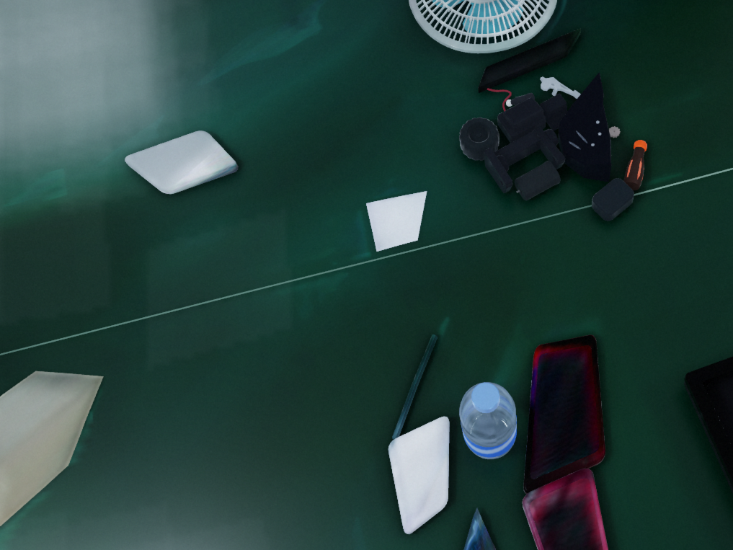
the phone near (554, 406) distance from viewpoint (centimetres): 136
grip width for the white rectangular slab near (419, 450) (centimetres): 7
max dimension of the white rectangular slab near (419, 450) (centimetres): 13
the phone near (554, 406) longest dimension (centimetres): 18
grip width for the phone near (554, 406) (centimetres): 9
